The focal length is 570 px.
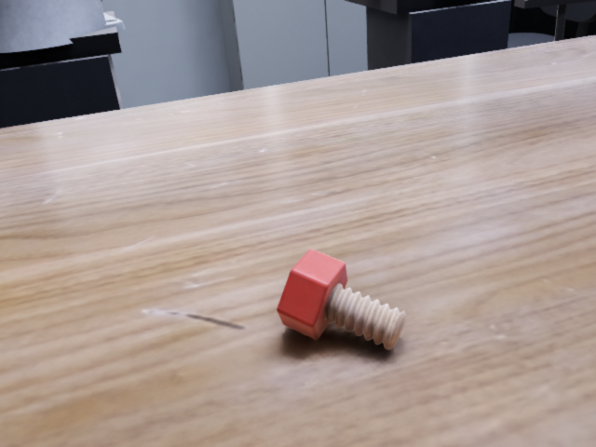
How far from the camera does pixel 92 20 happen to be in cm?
62.6

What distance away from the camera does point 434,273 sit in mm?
198

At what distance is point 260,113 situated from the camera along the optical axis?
37.9cm

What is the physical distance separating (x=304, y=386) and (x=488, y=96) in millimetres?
279

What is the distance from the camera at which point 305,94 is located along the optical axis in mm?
410

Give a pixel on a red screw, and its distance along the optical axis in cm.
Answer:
(314, 278), 16.1 cm

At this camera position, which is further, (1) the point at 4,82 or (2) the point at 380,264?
(1) the point at 4,82

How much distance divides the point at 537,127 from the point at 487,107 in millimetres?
44

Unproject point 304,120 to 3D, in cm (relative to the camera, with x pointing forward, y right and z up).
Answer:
(35.8, 0.4, 6.5)

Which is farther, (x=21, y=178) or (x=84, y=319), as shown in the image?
(x=21, y=178)

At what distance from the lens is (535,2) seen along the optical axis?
5.974 ft

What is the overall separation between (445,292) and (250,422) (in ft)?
0.26

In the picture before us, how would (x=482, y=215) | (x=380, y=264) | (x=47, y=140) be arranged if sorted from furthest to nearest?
1. (x=47, y=140)
2. (x=482, y=215)
3. (x=380, y=264)

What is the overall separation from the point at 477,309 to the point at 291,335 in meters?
0.06

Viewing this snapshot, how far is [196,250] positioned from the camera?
226 mm

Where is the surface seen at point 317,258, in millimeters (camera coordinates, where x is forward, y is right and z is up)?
(169, 6, -10)

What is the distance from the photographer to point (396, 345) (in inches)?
6.58

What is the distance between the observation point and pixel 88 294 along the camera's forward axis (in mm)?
204
